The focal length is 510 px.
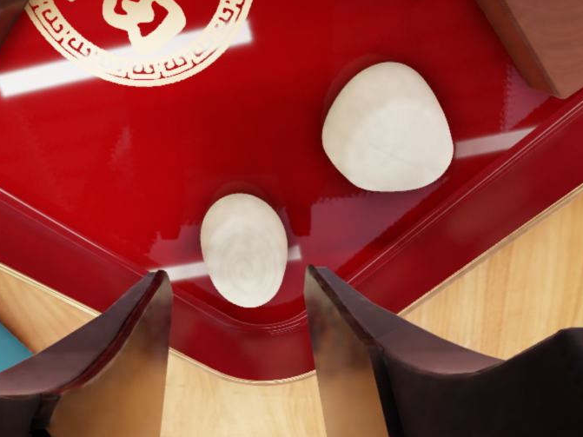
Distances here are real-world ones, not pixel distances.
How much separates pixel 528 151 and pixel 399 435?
0.10 m

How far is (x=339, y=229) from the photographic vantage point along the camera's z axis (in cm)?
16.5

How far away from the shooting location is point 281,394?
0.718 feet

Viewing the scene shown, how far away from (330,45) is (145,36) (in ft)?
0.15

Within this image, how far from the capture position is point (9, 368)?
0.251 feet

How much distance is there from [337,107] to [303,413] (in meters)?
0.15

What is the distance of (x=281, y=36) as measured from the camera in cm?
12.8

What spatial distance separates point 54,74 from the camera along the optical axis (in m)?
0.12

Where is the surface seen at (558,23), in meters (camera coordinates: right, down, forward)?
(0.057, -0.042, 0.121)

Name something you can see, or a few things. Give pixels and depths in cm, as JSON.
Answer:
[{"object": "white oval chocolate", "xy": [260, 244], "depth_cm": 15.0}]

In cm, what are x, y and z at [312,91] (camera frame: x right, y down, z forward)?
(0.5, -3.3, 13.7)

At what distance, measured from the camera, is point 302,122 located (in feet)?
0.47

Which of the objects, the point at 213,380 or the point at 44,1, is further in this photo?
the point at 213,380

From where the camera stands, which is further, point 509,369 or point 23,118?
point 23,118

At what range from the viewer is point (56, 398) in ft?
0.19

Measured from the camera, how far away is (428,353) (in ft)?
0.28

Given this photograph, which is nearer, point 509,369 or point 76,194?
point 509,369

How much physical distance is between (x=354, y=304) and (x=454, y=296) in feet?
0.30
